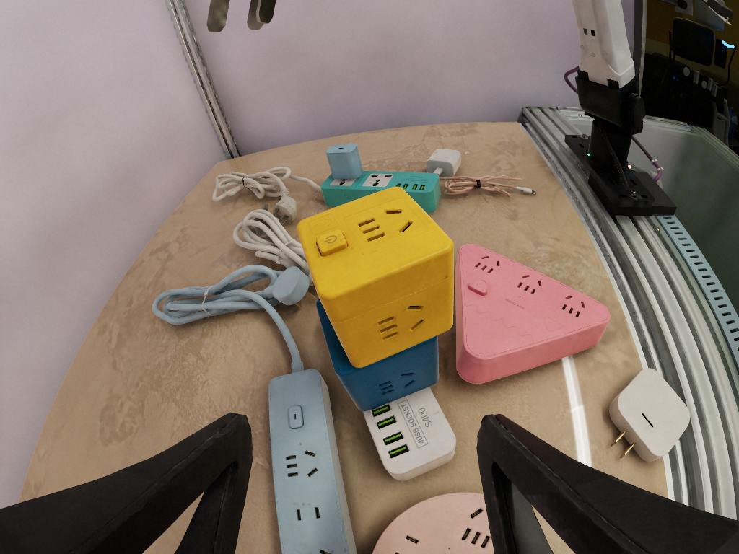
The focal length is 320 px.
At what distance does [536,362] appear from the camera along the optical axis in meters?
0.211

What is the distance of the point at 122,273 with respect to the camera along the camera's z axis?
1.507 feet

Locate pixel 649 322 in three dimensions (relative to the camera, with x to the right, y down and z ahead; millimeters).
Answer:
(289, 47, 244)

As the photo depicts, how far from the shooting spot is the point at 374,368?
6.62 inches

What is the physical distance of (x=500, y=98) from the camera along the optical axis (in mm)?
614

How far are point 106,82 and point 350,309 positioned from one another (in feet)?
2.088

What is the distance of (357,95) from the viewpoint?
2.143 feet

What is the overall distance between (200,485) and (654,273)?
1.335 ft

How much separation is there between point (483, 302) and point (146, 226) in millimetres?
602

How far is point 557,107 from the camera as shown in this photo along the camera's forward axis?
0.592m

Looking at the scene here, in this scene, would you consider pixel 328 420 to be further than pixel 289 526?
Yes

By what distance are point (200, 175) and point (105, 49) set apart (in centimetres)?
38.1

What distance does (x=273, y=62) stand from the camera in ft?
1.963

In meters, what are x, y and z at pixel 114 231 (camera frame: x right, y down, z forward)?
(-0.448, -0.081, 0.440)

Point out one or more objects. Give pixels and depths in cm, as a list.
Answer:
- pink triangular power strip [493,330]: 21.3 cm
- blue cube adapter [416,372]: 18.7 cm
- yellow cube socket adapter [359,283]: 12.4 cm
- white charger plug [639,407]: 16.5 cm
- light blue power strip cord [291,345]: 27.4 cm

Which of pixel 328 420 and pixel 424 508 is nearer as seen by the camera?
pixel 424 508

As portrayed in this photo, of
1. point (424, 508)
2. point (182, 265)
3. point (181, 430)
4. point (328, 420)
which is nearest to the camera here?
point (424, 508)

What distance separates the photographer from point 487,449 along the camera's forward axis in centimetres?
7.9
